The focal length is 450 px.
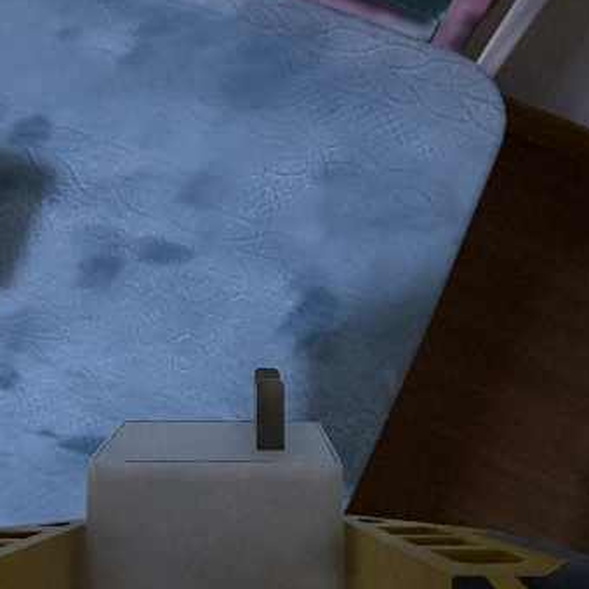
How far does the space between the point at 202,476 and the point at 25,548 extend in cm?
3.3

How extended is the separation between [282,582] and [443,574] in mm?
47

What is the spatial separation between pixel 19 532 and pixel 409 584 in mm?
71

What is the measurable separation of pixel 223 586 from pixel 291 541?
16mm

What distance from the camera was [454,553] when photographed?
0.073 m

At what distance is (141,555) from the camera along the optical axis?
0.297ft

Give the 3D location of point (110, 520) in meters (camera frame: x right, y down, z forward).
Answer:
(-0.038, 0.045, 0.089)

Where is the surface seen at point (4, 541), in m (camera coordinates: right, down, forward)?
(-0.050, 0.042, 0.073)

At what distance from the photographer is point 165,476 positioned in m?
0.091

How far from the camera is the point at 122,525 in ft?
0.295

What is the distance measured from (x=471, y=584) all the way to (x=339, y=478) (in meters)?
0.041

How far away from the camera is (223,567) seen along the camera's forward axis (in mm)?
93

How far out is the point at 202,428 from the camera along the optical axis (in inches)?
4.45

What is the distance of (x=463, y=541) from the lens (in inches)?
3.32

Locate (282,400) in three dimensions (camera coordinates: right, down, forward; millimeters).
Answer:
(-4, 23, 101)

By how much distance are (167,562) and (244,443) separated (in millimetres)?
27

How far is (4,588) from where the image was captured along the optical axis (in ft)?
0.208

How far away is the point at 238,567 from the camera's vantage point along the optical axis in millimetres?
93
